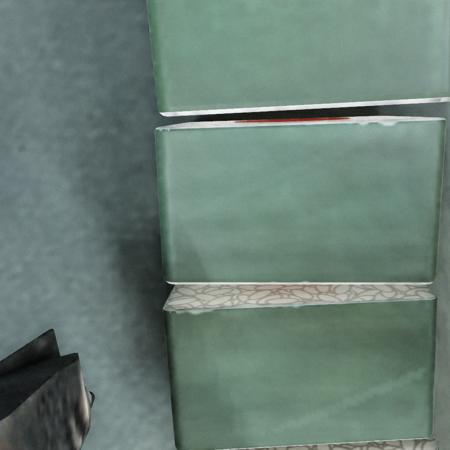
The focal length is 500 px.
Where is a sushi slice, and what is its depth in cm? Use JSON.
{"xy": [301, 196], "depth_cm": 6.3}
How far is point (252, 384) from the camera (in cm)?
6.8
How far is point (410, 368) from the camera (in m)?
0.068
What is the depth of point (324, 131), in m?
0.061
